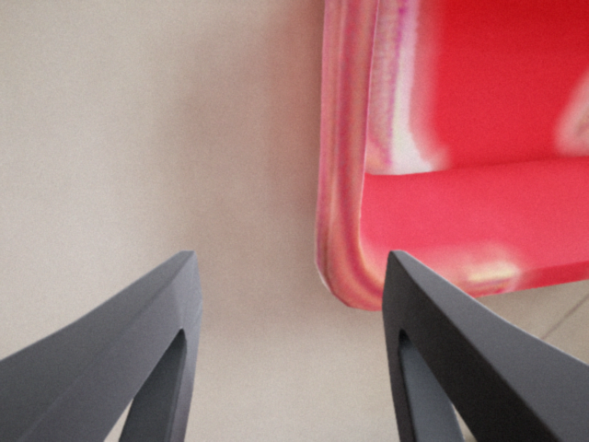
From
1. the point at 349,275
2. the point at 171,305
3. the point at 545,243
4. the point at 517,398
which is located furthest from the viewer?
the point at 545,243

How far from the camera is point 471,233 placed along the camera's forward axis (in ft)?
0.58

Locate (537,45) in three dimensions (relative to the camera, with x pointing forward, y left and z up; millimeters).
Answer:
(176, -90, 65)

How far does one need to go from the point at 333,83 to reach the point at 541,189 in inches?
4.72

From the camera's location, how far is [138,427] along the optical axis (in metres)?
0.07

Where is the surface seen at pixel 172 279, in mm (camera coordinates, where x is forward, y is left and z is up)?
(72, 18, -9)

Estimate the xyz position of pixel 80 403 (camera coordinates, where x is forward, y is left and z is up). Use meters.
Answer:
(0.044, 0.020, -0.017)

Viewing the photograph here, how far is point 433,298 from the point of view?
0.06 metres

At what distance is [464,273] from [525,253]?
0.03 meters

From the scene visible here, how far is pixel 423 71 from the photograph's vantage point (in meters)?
0.17

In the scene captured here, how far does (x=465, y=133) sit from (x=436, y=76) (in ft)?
0.09

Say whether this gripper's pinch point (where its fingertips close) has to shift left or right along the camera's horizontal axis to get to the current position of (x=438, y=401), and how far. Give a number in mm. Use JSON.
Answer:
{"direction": "right", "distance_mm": 23}

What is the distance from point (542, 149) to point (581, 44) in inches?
1.66

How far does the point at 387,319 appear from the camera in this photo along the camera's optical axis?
8.9cm

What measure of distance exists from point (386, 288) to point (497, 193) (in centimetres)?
12.0

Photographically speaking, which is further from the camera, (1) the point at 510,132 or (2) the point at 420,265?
(1) the point at 510,132

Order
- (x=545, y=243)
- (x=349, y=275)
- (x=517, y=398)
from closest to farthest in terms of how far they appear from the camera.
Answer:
(x=517, y=398) → (x=349, y=275) → (x=545, y=243)

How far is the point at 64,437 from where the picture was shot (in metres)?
0.04

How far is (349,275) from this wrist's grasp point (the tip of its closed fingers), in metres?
0.06

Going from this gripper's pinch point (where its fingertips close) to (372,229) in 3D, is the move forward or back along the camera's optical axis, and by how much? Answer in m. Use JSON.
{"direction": "forward", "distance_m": 0.075}

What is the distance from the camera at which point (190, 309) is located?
8.4 centimetres

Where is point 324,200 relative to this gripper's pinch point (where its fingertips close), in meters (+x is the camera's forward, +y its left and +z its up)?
(0.044, -0.009, 0.017)

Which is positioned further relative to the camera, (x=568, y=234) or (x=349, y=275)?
(x=568, y=234)

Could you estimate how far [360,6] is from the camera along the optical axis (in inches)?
4.29

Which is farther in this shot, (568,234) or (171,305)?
(568,234)

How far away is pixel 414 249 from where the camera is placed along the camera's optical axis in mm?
169

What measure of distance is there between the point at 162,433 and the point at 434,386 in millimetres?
43
